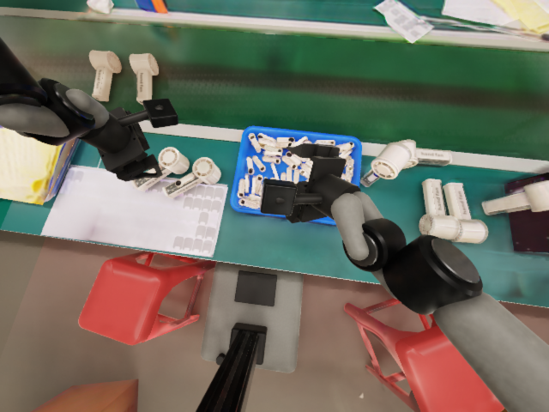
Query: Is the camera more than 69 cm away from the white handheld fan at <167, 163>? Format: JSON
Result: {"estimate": false}
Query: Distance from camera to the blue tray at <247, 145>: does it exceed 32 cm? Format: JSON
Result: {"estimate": true}
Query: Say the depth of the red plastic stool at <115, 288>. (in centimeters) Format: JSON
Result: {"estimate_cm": 77.1}
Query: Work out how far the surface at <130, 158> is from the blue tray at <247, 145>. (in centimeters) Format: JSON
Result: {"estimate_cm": 31.4}
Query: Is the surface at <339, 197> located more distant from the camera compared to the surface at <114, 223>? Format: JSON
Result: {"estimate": false}
